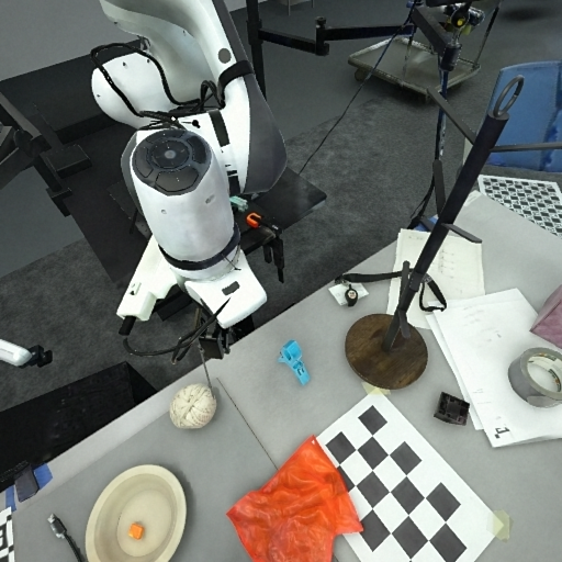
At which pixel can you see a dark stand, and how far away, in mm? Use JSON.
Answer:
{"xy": [381, 347], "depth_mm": 712}

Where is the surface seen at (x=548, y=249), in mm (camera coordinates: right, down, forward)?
(688, -80, 870)

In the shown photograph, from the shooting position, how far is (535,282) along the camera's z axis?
81.2 centimetres

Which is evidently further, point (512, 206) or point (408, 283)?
point (512, 206)

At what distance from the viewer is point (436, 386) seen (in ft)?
2.225

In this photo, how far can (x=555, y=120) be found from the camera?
1289 mm

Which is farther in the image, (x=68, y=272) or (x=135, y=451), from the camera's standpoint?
(x=68, y=272)

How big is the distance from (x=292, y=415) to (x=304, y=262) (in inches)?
49.21

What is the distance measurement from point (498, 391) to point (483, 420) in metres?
0.073

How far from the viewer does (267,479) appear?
59.3 cm

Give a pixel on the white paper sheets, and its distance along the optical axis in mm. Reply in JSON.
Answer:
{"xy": [469, 340], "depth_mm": 725}

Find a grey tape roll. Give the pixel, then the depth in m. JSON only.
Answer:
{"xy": [523, 384], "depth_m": 0.632}

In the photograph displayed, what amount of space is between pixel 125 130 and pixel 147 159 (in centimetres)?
119.3

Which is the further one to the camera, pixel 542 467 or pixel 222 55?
pixel 542 467

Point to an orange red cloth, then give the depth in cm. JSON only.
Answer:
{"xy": [298, 525], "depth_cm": 53.9}

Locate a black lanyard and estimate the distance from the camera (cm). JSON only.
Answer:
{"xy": [367, 279], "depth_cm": 82.9}

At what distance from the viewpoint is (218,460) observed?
61.6cm

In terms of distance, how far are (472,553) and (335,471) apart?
0.230 meters

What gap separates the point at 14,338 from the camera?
1.672m

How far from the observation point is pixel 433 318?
2.506 ft

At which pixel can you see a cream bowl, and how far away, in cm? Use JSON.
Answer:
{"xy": [161, 493], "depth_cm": 58.8}

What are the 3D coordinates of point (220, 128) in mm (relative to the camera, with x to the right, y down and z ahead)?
(-65, -163, 363)

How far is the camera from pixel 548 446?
0.604m
